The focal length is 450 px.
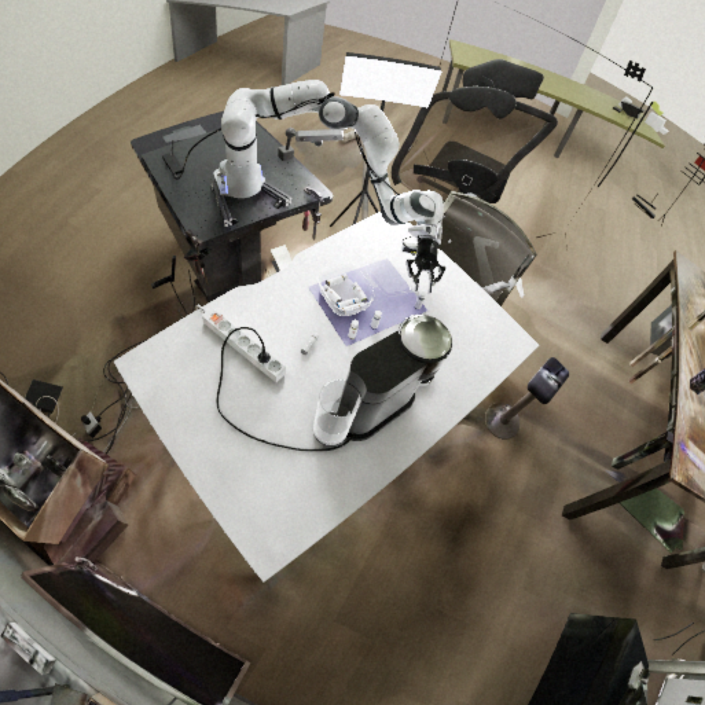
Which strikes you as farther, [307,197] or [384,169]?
[307,197]

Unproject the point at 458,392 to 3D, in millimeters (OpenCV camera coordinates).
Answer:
(333, 123, 1378)

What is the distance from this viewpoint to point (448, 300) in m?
1.557

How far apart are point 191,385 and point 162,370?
10.8 cm

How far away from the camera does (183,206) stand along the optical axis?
158.3cm

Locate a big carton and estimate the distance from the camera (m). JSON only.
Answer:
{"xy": [15, 439], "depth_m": 1.343}

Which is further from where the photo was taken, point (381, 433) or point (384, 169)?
point (384, 169)

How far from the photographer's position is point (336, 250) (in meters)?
1.595

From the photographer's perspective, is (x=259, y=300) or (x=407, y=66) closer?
(x=259, y=300)

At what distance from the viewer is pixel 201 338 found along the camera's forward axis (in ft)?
4.395

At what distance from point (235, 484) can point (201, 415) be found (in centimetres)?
22.6

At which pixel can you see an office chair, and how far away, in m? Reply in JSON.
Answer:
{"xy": [485, 153], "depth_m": 2.283}

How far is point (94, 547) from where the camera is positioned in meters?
1.470

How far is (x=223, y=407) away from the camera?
1.240 metres

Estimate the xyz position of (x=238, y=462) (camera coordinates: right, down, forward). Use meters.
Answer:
(-0.310, 0.299, 1.168)

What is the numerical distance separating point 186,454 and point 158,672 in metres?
0.753

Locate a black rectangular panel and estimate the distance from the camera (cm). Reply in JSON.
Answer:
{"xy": [150, 649], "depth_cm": 117.4}

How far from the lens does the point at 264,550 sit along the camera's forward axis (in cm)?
106.1

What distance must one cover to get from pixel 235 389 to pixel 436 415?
23.71 inches

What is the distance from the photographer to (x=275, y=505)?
112.6 centimetres

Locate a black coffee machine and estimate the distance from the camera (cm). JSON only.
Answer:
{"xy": [381, 364], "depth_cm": 104.4}
